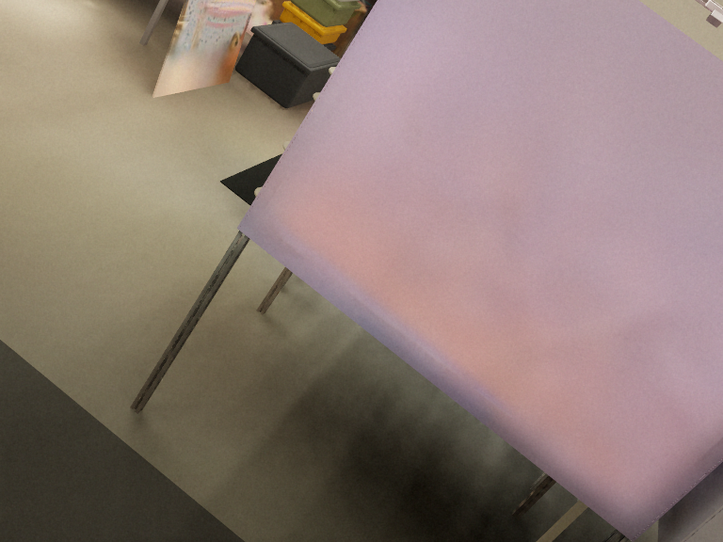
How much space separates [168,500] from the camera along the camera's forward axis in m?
2.362

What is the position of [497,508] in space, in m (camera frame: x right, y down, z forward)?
(0.494, 0.864, 3.170)

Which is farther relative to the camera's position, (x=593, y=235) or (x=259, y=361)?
(x=259, y=361)

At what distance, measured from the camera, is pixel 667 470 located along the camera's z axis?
2044 mm

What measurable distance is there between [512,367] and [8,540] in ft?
4.082

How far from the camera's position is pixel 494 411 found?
2.150 m

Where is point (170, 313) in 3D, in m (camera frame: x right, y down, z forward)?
(-0.654, 0.147, 2.990)

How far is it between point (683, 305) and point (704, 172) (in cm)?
29.7

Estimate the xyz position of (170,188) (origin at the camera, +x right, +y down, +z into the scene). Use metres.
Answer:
(-0.794, -0.343, 3.635)

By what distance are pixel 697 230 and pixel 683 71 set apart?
336 millimetres

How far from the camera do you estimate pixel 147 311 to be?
2928 millimetres

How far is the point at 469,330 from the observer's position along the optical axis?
210.8 cm

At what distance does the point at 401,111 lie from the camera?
2000mm

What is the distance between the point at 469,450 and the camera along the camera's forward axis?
3.362 metres

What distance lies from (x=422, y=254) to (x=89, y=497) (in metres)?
1.051

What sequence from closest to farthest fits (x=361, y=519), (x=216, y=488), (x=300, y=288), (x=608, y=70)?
(x=608, y=70)
(x=216, y=488)
(x=361, y=519)
(x=300, y=288)

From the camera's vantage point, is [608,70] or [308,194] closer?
[608,70]

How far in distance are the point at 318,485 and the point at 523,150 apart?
1.333 meters

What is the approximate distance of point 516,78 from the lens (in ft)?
6.209

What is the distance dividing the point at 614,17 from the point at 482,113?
0.337m

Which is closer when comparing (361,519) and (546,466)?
(546,466)

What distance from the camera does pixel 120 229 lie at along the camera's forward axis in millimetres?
3209

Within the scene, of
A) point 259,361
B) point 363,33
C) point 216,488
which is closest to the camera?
point 363,33
